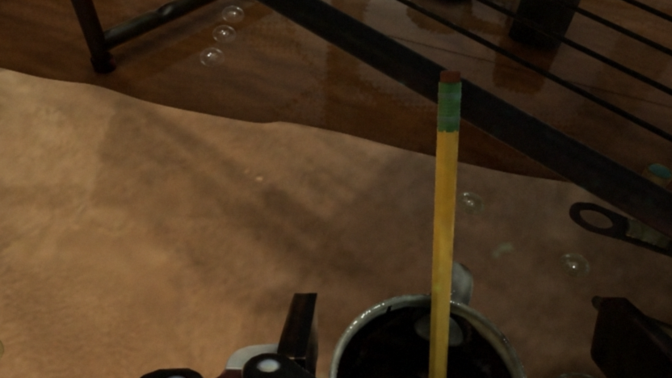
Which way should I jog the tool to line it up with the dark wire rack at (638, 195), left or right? Going by the photo, right.
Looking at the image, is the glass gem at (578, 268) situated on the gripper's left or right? From what I can see, right.
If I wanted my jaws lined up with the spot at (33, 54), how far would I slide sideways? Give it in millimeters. My estimate is 283mm left.
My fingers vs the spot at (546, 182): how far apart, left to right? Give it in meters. It's 0.109m right.
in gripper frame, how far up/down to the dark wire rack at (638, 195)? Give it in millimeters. Shift 32mm up.
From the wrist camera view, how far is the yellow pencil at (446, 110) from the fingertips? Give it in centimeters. Around 6.5cm, I'd say.
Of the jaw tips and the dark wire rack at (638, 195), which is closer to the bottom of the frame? The jaw tips are closer to the bottom edge than the dark wire rack at (638, 195).
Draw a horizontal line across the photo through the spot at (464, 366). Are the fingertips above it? Yes.
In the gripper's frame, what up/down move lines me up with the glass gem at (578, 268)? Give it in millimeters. It's 47mm down in the gripper's frame.
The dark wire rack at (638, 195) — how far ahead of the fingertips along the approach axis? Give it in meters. Roughly 0.021m ahead of the tips.
